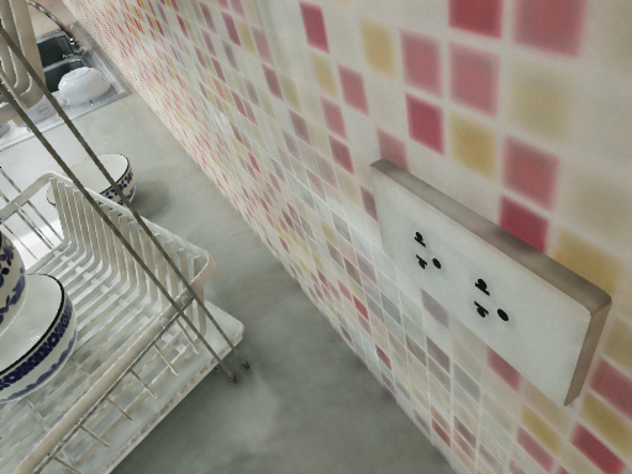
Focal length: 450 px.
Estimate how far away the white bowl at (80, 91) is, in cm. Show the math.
Actual span ~ 12.7 cm
Opposite edges: (61, 93), (103, 76)
Apparent span = sqrt((103 - 61)**2 + (93 - 76)**2) = 45 px
Distance = focal length * actual span / apparent span = 450 * 12.7 / 45 = 127.0 cm
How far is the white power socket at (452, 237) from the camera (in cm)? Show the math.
Actual span ~ 12.1 cm
Opposite edges: (369, 166), (592, 357)
Apparent span = sqrt((592 - 369)**2 + (357 - 166)**2) = 294 px
Distance = focal length * actual span / apparent span = 450 * 12.1 / 294 = 18.5 cm
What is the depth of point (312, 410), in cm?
47.5
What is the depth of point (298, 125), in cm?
30.2
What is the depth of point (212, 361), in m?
0.50
